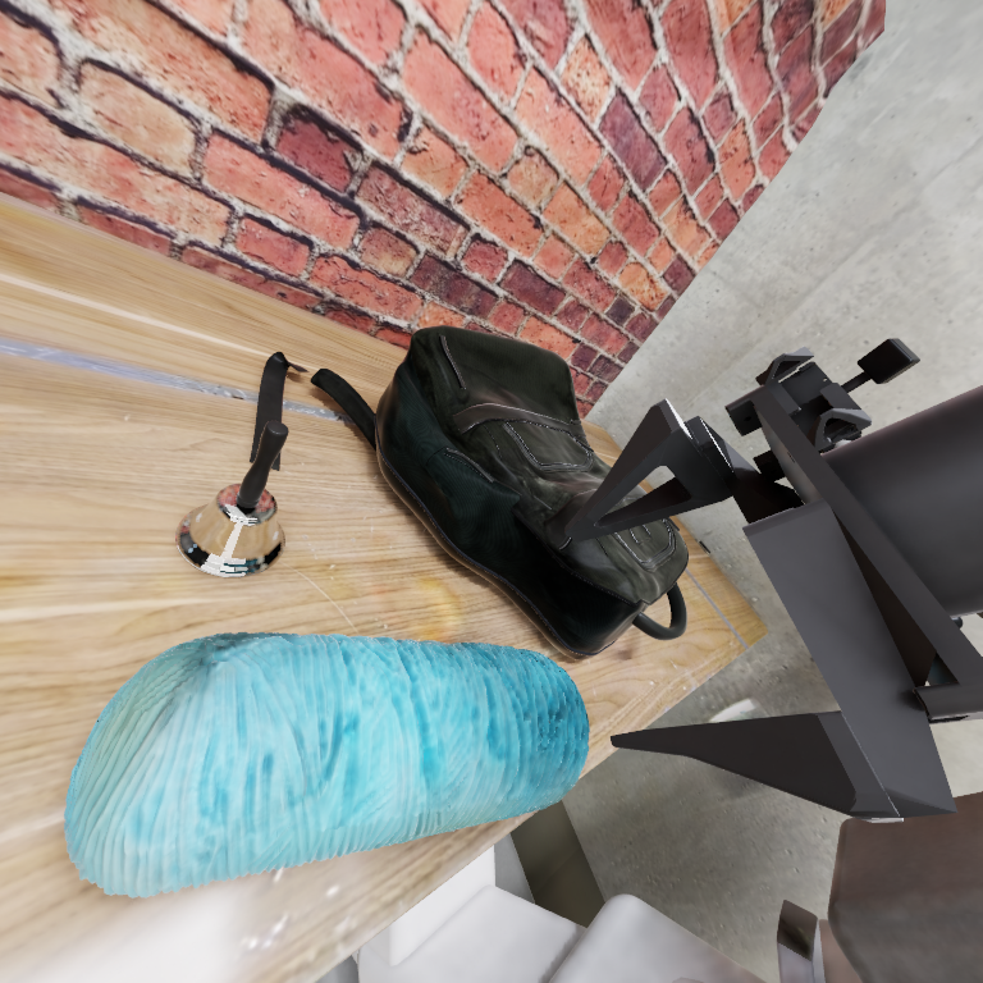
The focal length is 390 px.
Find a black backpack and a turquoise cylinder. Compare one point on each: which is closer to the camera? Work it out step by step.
Black backpack: at (463, 476), depth ≈ 38.7 cm
Turquoise cylinder: at (431, 719), depth ≈ 20.8 cm
Compare the depths: 20.8 < 38.7
Answer: turquoise cylinder
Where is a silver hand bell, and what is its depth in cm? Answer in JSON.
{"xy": [231, 534], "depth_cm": 28.3}
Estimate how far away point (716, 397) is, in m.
1.070
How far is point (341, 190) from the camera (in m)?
0.533
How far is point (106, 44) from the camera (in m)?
0.369
